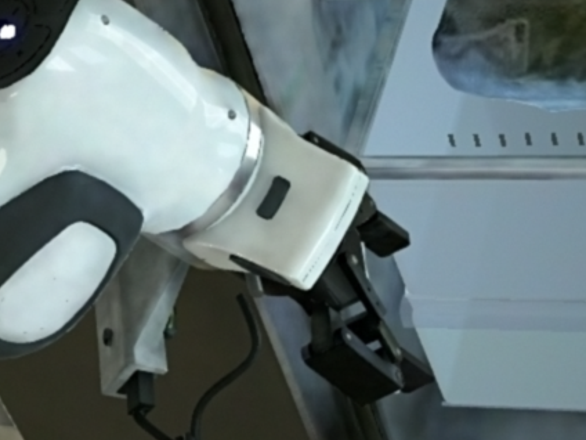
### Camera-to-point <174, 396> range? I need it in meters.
around 1.98m

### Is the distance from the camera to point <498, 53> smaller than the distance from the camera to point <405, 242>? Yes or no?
no

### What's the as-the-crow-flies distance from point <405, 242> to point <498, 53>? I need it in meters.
around 0.82m

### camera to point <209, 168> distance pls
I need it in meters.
around 0.88m

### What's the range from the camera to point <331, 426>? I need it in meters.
around 2.02m

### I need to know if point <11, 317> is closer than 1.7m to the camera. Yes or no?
yes

